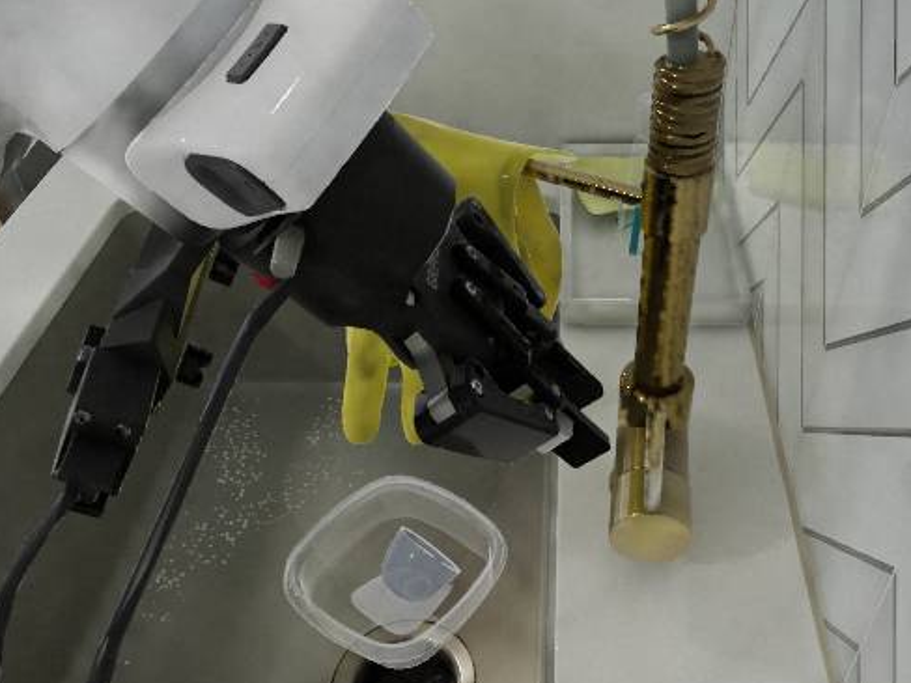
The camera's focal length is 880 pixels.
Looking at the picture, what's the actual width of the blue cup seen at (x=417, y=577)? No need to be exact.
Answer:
6 centimeters
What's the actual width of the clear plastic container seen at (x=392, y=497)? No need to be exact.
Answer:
17 centimeters
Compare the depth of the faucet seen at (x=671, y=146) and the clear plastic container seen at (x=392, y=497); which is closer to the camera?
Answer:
the faucet
